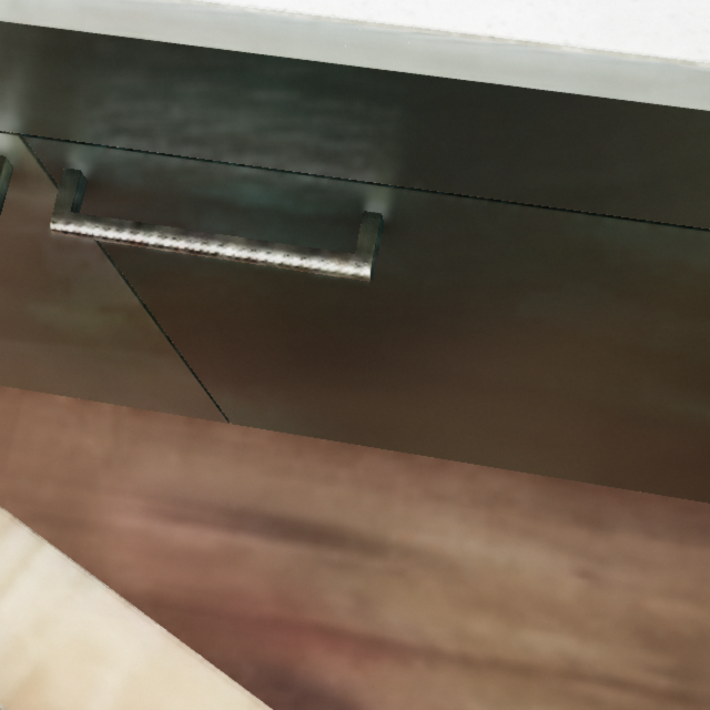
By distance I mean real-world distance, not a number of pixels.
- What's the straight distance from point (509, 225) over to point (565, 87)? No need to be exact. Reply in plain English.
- A string stretched from point (509, 225) to point (565, 87) would measure 0.20 m.
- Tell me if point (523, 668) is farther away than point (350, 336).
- yep
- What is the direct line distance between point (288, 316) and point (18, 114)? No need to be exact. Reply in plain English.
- Measured point to point, point (288, 316) and point (18, 114) are 0.28 m apart.
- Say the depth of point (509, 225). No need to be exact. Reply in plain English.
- The depth of point (509, 225) is 0.76 m.
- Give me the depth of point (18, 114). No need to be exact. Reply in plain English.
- Relative to the camera, point (18, 114) sits at a depth of 0.74 m.
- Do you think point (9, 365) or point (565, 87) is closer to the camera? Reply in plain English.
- In the depth comparison of point (9, 365) and point (565, 87), the closer one is point (565, 87).
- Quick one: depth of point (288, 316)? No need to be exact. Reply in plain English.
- The z-distance from the camera to point (288, 316) is 0.98 m.
